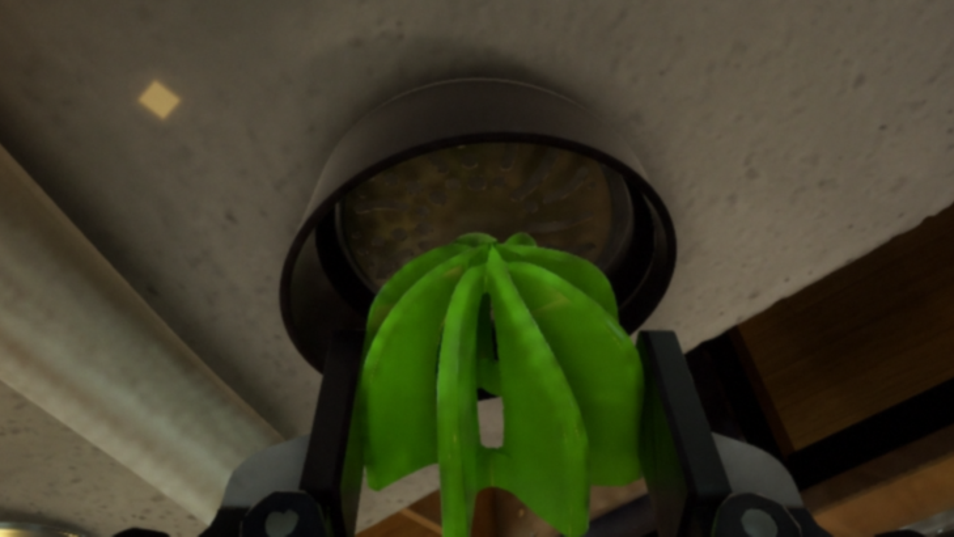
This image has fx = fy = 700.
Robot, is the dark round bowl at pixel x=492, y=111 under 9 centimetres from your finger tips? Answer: Yes
